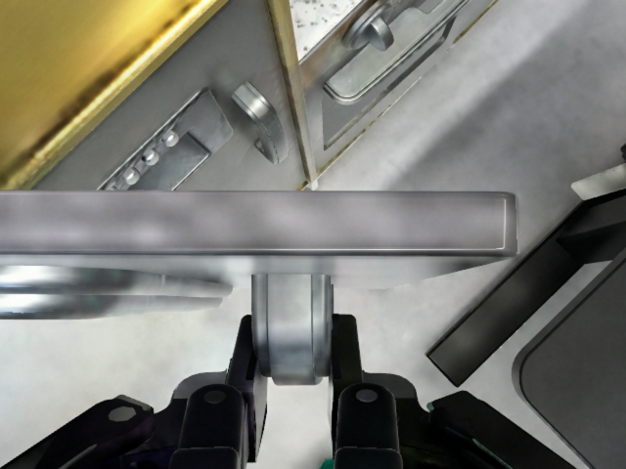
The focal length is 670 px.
quick q: the spot at pixel [609, 165] under 90 cm from the cam? Yes or no? No
What's the z-distance of the spot at pixel [10, 417] from the camera? I need it in centimetres. Seen from the camera, the spot at pixel [10, 417] lies at a depth of 107.6 cm.
quick check: the spot at pixel [68, 28] or the spot at pixel [126, 394] closer to cam? Comparing the spot at pixel [68, 28] with the spot at pixel [126, 394], the nearer to the camera is the spot at pixel [68, 28].
How far is the oven knob near [376, 28] from me, looking through this camera? I need it in centimetres. The estimated depth of the oven knob near [376, 28] from the camera is 56.7 cm.
From where this photo was taken, how far away is the spot at pixel [190, 208]? I need it in centimetres. The spot at pixel [190, 208] lies at roughly 9.2 cm from the camera.
Report the point-to-point distance between the spot at pixel [10, 417] and the oven knob near [376, 28]. I need it in centimetres. The Euclidean distance from the spot at pixel [10, 417] to the oven knob near [376, 28] measures 87.2 cm.
The spot at pixel [20, 333] to the spot at pixel [190, 208], how far? I need it in centimetres. The real-world distance between the spot at pixel [20, 333] and the spot at pixel [190, 208] is approximately 110.7 cm.
distance from camera to the spot at pixel [389, 224]? I need it in centimetres. The picture puts the spot at pixel [389, 224] at a depth of 9.1 cm.
